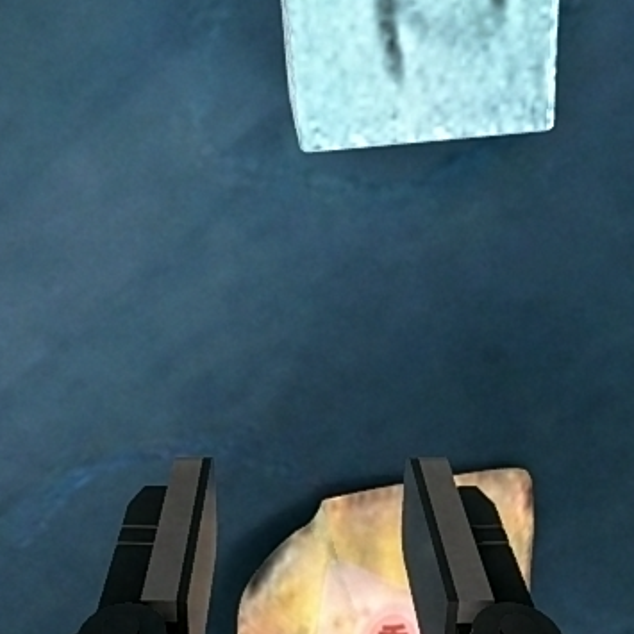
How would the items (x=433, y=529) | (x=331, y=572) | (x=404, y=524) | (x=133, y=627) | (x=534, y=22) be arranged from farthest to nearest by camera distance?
1. (x=331, y=572)
2. (x=534, y=22)
3. (x=404, y=524)
4. (x=433, y=529)
5. (x=133, y=627)

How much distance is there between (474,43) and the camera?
22.2 centimetres

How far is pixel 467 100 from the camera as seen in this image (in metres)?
0.23

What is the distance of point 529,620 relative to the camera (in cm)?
12.1

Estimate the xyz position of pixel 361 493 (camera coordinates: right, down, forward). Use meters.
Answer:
(0.018, 0.071, 0.361)

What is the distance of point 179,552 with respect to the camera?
0.440ft

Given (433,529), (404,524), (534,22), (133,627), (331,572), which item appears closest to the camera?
(133,627)

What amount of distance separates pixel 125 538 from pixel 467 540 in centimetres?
5.4

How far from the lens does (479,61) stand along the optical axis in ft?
0.74

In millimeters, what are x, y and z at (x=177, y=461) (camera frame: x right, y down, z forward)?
(-24, 25, 155)

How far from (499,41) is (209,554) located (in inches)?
5.75

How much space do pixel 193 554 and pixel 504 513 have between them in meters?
0.25

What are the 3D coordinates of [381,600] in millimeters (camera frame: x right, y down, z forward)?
(25, 110, 349)

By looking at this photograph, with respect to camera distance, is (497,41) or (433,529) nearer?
(433,529)

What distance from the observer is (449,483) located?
0.15 meters

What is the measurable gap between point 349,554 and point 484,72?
20.5cm

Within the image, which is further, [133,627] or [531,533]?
[531,533]

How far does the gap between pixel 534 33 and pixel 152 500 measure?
0.496 ft

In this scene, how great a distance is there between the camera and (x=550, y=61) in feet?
0.74

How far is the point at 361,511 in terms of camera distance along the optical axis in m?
0.36

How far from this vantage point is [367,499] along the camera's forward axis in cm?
36.0

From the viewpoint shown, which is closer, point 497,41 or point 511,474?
point 497,41

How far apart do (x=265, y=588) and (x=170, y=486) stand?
0.752ft
